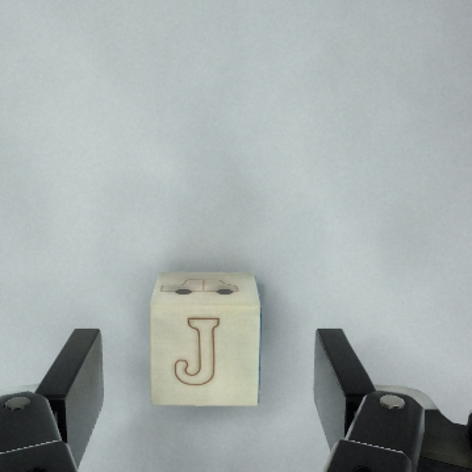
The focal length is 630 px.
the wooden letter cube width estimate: 3 centimeters
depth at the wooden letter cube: 17 centimeters
